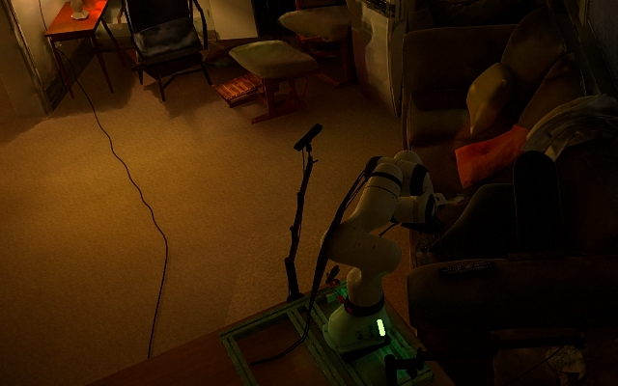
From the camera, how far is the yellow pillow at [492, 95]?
3.64m.

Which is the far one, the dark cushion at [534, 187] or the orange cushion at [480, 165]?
The orange cushion.

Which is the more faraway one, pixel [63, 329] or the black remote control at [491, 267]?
Pixel [63, 329].

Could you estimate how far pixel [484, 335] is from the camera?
2.89m.

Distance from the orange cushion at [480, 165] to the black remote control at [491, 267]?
0.88m.

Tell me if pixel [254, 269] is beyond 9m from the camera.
No.

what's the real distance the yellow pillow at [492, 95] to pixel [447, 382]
1.74m.

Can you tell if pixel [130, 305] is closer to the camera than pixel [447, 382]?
No.

